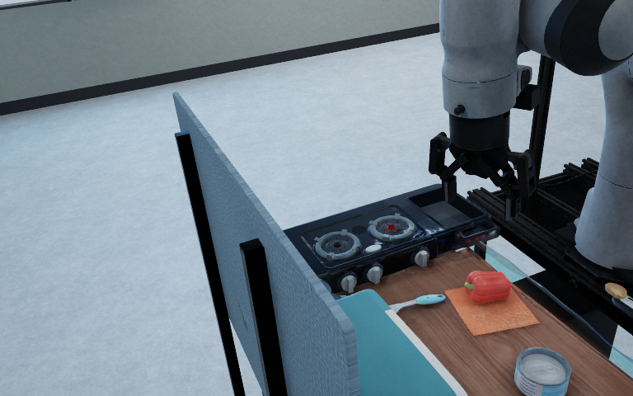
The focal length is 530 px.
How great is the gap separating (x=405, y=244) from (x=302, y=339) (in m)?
0.46

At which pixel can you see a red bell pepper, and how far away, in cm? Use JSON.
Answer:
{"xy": [499, 286], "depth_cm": 82.0}

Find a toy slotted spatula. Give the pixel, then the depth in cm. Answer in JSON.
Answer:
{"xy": [416, 301], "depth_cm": 83.7}

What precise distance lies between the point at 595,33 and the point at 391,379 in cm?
39.8

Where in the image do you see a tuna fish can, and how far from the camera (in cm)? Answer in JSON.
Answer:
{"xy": [537, 364], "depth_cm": 69.4}

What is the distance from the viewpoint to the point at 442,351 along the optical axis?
76.0 cm

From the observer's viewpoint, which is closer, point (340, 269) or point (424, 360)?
point (424, 360)

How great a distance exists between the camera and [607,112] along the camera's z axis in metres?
0.80

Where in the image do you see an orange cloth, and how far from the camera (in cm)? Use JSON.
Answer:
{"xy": [504, 309], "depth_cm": 81.9}

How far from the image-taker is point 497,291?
2.693 feet

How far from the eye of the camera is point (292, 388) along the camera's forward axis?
61.8 centimetres

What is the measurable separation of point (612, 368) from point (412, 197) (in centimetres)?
47.3

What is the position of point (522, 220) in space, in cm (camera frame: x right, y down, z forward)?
(40.5, 4.5, 103.7)

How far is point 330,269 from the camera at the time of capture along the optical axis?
0.88 m

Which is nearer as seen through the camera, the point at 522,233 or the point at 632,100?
the point at 632,100

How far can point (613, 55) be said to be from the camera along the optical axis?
53.0 cm

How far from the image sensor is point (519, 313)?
80.9 centimetres

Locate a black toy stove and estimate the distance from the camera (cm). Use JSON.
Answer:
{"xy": [409, 225], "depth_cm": 96.9}

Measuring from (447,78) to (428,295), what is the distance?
0.37 meters

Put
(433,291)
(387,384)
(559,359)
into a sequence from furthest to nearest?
(433,291)
(559,359)
(387,384)

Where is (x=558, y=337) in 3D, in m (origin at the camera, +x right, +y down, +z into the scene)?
(0.352, 0.202, 0.765)

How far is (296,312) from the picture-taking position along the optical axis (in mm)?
494
